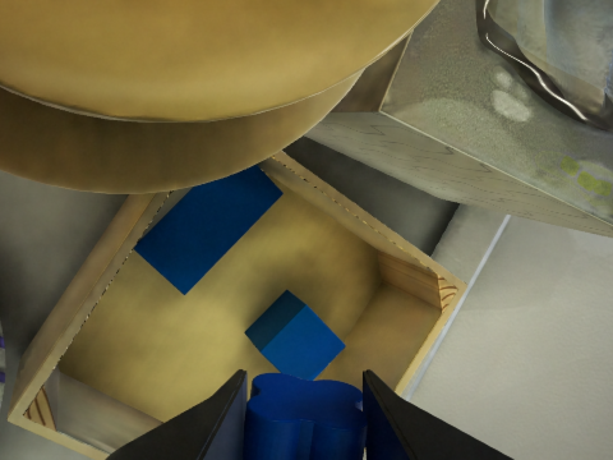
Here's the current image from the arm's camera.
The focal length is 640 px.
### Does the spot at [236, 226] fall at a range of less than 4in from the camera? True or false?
False

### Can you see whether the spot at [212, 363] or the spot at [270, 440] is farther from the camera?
The spot at [212, 363]

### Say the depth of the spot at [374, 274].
Approx. 12.7in

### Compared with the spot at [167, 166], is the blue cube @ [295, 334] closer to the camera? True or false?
False

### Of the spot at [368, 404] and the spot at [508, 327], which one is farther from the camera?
The spot at [508, 327]

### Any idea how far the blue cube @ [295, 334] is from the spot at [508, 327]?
Approx. 4.2in

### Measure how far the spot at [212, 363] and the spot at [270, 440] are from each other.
Approx. 5.0in

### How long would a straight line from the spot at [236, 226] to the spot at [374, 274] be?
Approx. 3.5in

